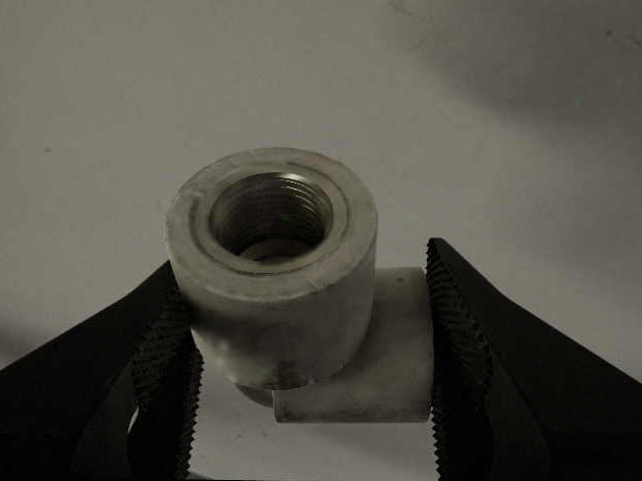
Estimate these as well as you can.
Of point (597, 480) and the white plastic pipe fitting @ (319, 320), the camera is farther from the white plastic pipe fitting @ (319, 320).
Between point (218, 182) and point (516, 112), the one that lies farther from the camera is point (516, 112).
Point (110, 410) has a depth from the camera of 85 mm.
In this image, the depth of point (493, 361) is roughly 93 mm.
